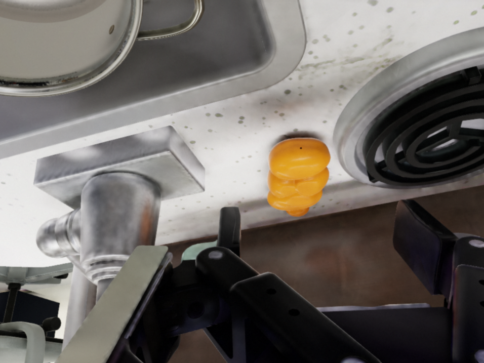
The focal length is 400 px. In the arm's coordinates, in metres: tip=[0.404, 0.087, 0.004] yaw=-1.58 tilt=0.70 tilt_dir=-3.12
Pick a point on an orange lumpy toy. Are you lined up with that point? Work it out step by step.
Orange lumpy toy: pixel (296, 194)
Spot straight below the gripper: (294, 90)
Error right in the image ~ 0.007 m
Error up in the image ~ -0.072 m
Image right, in the arm's axes = (cos(yaw), sin(yaw)) = (cos(-1.58), sin(-1.58)) = (-0.009, -1.000)
Image up, in the arm's axes = (-sin(yaw), cos(yaw)) = (1.000, -0.009)
Move = error right * image right + error up * image up = 0.007 * (-0.009, -1.000) + (-0.072) * (1.000, -0.009) = (-0.072, -0.006) m
New position = tip + move = (0.404, 0.087) + (-0.072, -0.006) = (0.332, 0.081) m
Length of the move = sqrt((-0.072)**2 + (-0.006)**2) = 0.072 m
Lined up (within 0.02 m)? 0.072 >= 0.02, so no
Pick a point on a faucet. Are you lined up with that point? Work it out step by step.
Faucet: pixel (153, 162)
Spot straight below the gripper: (294, 90)
Error right in the image ~ -0.079 m
Error up in the image ~ -0.034 m
Image right, in the arm's axes = (cos(yaw), sin(yaw)) = (cos(-1.58), sin(-1.58)) = (-0.009, -1.000)
Image up, in the arm's axes = (-sin(yaw), cos(yaw)) = (1.000, -0.009)
Move = error right * image right + error up * image up = -0.079 * (-0.009, -1.000) + (-0.034) * (1.000, -0.009) = (-0.033, 0.079) m
New position = tip + move = (0.404, 0.087) + (-0.033, 0.079) = (0.371, 0.166) m
Length of the move = sqrt((-0.033)**2 + 0.079**2) = 0.086 m
Lined up (within 0.02 m)? 0.086 >= 0.02, so no
